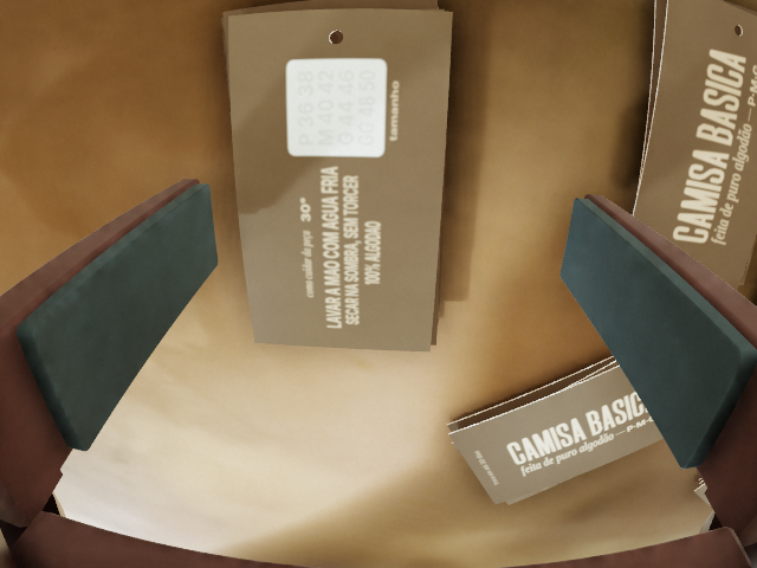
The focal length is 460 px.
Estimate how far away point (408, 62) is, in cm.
9.1
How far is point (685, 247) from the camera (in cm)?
11.8
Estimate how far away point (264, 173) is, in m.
0.103
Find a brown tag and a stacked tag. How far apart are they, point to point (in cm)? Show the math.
Brown tag: at (512, 463), depth ≈ 15.9 cm
Stacked tag: at (335, 273), depth ≈ 11.5 cm
Gap across the image ≈ 9.2 cm
Depth gap = 15.9 - 11.5 = 4.4 cm
Distance = sqrt(gap across the image^2 + depth gap^2) = sqrt(9.2^2 + 4.4^2) = 10.2 cm
